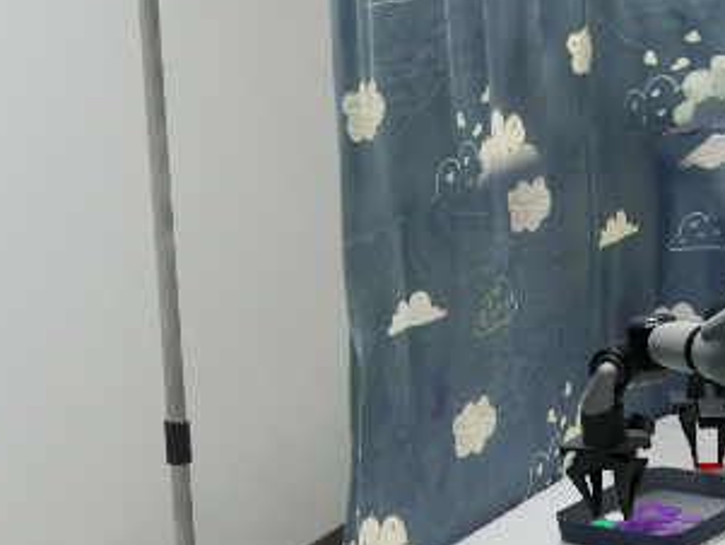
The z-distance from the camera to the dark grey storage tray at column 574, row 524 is 3.13 meters.
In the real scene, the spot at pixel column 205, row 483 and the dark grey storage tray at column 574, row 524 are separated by 1.87 meters, point to point.
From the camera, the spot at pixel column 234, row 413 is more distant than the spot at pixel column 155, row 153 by 2.29 meters.
